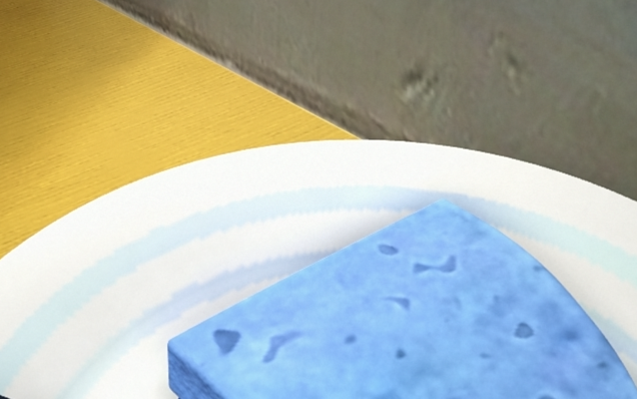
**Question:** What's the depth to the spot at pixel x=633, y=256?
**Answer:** 0.203 meters

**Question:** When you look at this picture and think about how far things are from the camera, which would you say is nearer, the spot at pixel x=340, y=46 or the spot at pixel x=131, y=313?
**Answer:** the spot at pixel x=131, y=313

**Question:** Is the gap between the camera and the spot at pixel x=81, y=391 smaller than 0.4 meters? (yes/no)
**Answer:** yes

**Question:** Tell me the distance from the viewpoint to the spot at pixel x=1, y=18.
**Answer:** 0.419 meters

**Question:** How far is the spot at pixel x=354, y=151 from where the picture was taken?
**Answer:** 0.219 meters

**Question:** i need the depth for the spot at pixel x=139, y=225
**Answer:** 0.201 meters

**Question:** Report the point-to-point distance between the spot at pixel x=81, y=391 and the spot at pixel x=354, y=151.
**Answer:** 0.076 meters

